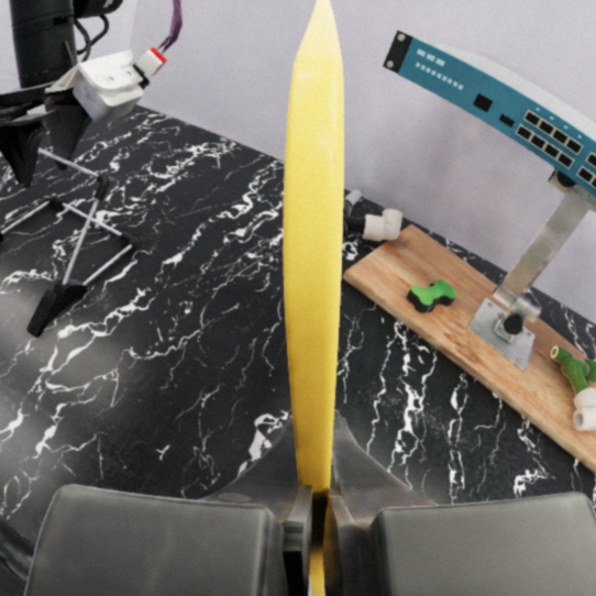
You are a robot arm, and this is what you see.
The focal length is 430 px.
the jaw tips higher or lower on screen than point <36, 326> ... lower
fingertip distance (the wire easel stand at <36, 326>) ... 0.352 m
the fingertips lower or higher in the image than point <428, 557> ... higher
